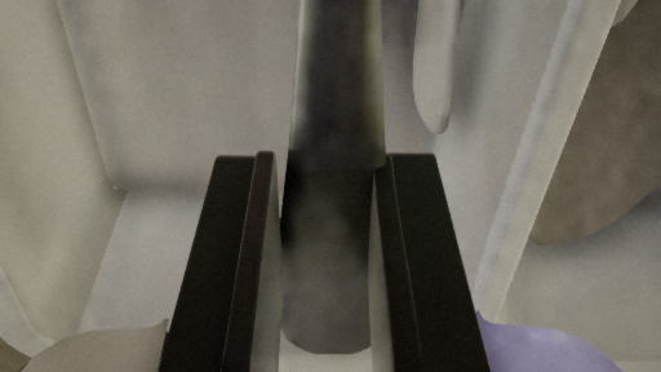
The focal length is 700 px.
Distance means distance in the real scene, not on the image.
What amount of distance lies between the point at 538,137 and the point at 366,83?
0.149 ft

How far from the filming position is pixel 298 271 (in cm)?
9.3

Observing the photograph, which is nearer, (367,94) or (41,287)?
(367,94)

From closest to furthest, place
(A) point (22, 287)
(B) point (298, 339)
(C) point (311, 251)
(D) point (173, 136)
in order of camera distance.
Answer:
(C) point (311, 251), (B) point (298, 339), (A) point (22, 287), (D) point (173, 136)

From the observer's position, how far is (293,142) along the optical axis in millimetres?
74

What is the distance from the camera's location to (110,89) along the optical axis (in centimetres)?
15.0

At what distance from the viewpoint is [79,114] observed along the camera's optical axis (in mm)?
150

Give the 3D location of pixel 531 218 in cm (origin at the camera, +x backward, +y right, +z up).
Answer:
(-11.6, 3.3, -0.5)

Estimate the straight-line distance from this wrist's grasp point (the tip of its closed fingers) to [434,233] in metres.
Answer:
0.023

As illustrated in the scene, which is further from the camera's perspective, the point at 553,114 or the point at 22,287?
the point at 22,287

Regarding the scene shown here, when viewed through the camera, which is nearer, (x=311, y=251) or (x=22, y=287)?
(x=311, y=251)

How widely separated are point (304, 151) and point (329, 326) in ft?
0.134

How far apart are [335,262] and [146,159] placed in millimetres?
89

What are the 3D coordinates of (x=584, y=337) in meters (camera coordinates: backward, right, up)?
(-0.153, 0.055, -0.033)

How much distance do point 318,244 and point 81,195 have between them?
88 mm

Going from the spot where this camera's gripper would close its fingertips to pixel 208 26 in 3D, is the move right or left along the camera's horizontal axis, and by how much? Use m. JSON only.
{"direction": "left", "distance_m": 0.024}

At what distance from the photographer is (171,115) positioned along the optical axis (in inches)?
6.14

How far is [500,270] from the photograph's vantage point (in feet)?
0.414

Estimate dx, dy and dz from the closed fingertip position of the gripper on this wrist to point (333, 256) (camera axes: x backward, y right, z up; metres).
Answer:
(-0.003, 0.001, -0.004)

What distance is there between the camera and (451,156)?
145mm

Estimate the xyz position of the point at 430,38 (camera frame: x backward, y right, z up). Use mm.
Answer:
(-125, 18, 26)

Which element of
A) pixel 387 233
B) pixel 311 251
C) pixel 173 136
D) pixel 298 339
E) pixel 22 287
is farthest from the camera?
pixel 173 136

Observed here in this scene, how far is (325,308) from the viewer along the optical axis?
102 mm

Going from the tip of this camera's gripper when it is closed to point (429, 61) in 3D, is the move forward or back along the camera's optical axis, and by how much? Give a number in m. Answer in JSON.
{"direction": "forward", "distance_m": 0.042}

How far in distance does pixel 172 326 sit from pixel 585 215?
4.92 inches

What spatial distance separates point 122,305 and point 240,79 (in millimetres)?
56

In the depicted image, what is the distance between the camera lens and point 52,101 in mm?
137
